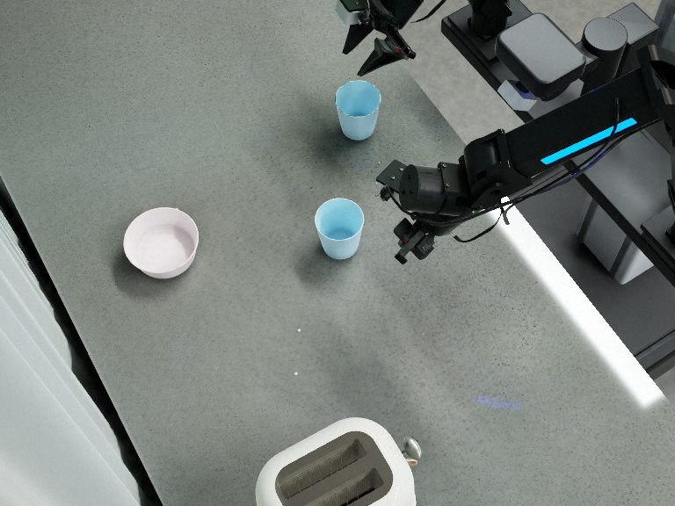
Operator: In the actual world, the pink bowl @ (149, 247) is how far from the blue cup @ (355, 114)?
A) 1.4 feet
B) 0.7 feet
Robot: A) 1.4 feet
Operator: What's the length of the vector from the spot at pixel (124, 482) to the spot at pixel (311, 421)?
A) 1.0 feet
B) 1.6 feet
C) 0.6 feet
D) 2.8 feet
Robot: A) 1.0 feet
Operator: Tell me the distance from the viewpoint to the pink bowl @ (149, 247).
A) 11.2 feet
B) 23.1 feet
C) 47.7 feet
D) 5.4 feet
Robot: D) 5.4 feet
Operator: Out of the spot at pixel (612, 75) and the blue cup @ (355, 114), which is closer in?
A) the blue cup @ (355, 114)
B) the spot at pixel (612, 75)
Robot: B) the spot at pixel (612, 75)
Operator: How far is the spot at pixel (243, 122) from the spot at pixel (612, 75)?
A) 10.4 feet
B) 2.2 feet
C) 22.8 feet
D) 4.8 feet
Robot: B) 2.2 feet
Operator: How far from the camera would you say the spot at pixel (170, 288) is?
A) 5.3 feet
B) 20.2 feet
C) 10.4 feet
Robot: A) 5.3 feet
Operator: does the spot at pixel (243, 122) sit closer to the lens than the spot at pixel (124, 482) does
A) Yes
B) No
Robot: B) No
